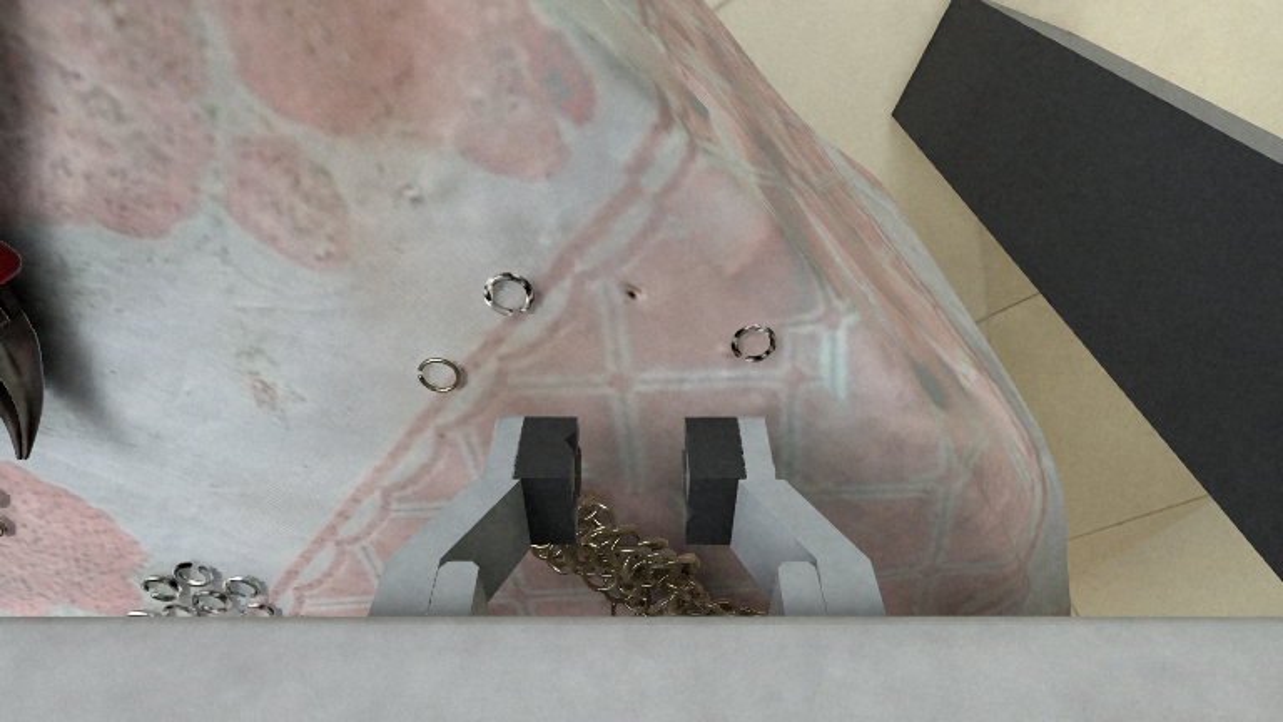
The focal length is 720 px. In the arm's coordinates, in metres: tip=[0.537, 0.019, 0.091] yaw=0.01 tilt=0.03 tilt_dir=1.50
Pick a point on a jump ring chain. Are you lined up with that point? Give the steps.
Jump ring chain: at (669, 569)
Spot straight below the gripper: (632, 387)
Gap right in the picture ≈ 0.008 m
Gap up in the picture ≈ -0.053 m
Picture right, in the arm's axes = (cos(yaw), sin(yaw)) = (cos(0.01), sin(0.01)) = (1.000, 0.010)
Picture up, in the arm's axes = (-sin(yaw), cos(yaw)) = (-0.010, 1.000)
Move = gap right × picture right + gap up × picture up = 0.008 × (1.000, 0.010) + (-0.053) × (-0.010, 1.000) = (0.009, -0.053) m
New position = tip + move = (0.537, 0.019) + (0.009, -0.053) = (0.546, -0.034) m
Length of the move = √(0.009² + (-0.053)²) = 0.054 m
Lined up (within 0.02 m)? 0.054 ≥ 0.02, so no
